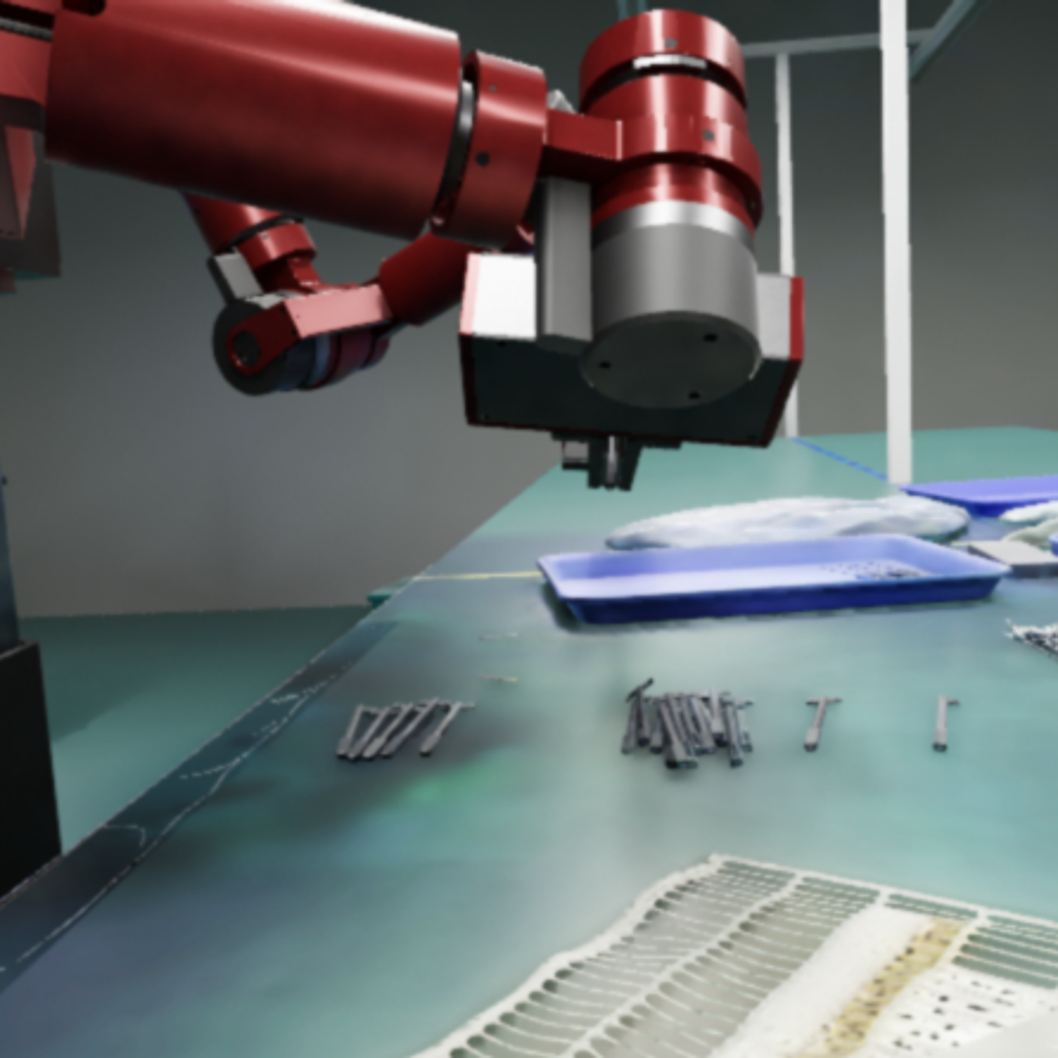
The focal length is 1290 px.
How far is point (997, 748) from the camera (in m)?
0.585
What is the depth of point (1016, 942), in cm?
38.3
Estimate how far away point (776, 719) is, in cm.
65.4
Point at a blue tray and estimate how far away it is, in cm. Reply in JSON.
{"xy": [717, 568], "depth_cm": 115.6}
